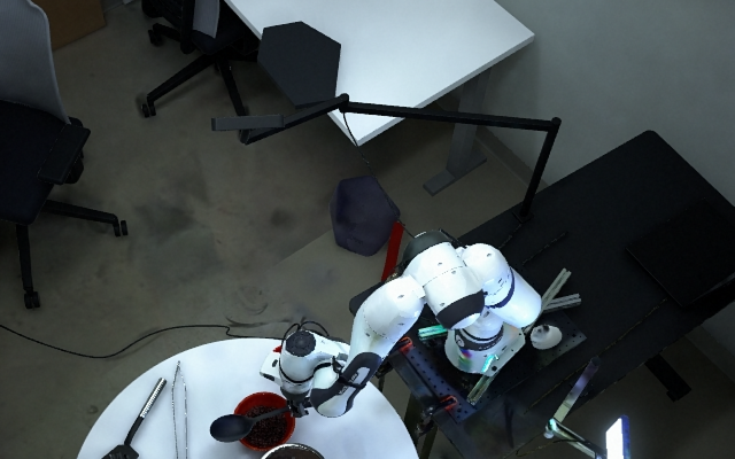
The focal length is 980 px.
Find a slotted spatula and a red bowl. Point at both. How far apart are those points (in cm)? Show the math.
Slotted spatula: pixel (153, 398), depth ≈ 261.3 cm
Red bowl: pixel (262, 397), depth ≈ 261.2 cm
Offset across the image ≈ 29.0 cm
Depth offset = 261.3 - 261.2 = 0.1 cm
Straight-line distance = sqrt(offset across the image^2 + depth offset^2) = sqrt(29.0^2 + 0.1^2) = 29.0 cm
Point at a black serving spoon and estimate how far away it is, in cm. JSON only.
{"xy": [232, 430], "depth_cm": 248.3}
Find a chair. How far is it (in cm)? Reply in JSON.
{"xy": [192, 24], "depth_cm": 366.2}
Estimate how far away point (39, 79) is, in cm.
325.2
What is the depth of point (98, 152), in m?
3.981
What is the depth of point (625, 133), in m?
3.381
